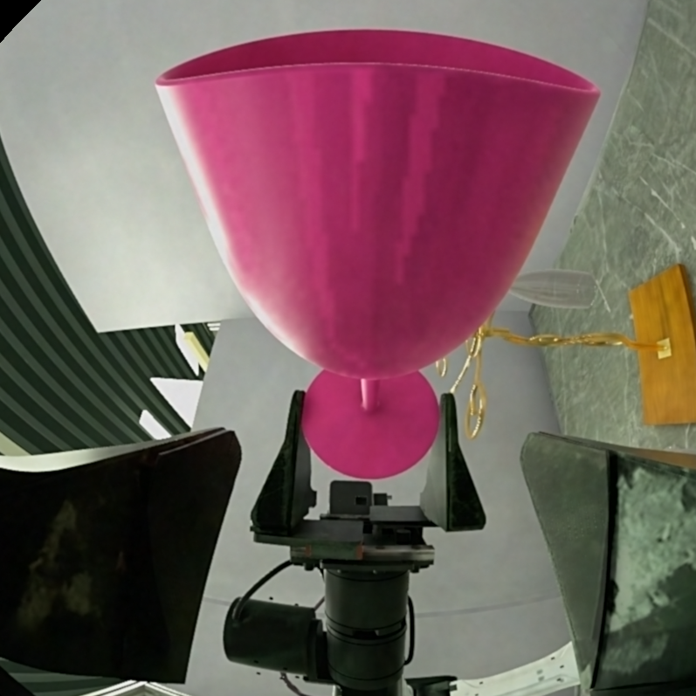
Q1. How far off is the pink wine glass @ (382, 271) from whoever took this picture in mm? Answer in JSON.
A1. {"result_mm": 49}

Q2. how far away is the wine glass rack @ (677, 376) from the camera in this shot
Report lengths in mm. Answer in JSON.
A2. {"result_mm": 303}

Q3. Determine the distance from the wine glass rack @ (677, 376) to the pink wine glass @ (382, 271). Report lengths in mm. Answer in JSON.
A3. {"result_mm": 493}

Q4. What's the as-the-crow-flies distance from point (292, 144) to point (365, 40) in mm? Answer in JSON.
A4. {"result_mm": 79}

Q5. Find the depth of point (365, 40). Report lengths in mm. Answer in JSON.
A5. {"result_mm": 74}

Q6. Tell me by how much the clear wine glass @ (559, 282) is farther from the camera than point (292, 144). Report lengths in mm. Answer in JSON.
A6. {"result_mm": 352}

